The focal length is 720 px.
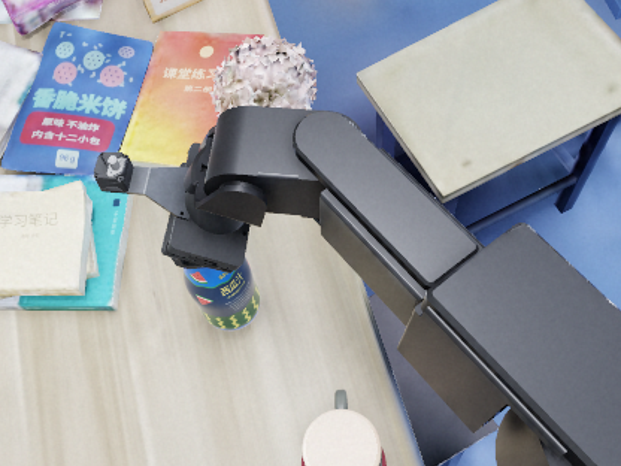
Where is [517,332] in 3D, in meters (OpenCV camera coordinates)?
(0.115, 0.057, 0.419)

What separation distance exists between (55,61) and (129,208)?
272 millimetres

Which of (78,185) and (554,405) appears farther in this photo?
(78,185)

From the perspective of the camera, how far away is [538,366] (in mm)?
409

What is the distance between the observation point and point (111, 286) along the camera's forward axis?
0.88 metres

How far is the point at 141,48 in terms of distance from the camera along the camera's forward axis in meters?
1.05

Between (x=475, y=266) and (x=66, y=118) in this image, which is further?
(x=66, y=118)

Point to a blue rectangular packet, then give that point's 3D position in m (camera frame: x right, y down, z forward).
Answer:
[61,102], at (-0.354, -0.187, 1.010)

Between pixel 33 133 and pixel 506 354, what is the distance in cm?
79.3

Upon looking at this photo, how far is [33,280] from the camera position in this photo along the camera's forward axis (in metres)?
0.85

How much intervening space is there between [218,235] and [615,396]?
1.068 ft

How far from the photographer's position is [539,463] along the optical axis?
1.363 ft

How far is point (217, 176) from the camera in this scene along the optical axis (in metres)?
0.52

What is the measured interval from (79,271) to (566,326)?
0.60 metres

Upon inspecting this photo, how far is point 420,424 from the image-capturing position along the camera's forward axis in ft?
3.60

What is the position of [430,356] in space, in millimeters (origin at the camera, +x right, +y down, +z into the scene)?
(76, 79, 465)

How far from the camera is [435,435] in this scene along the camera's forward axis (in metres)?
1.09

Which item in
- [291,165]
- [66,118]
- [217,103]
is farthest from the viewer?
[66,118]
